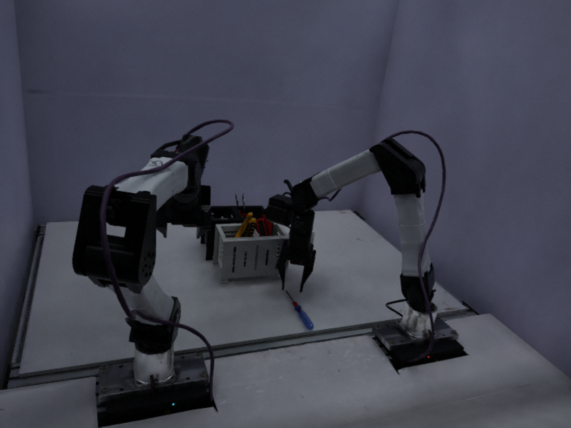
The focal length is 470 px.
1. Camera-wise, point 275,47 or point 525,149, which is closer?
Point 525,149.
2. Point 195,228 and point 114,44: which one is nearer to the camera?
Point 114,44.
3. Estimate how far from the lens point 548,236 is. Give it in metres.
About 1.12 m.
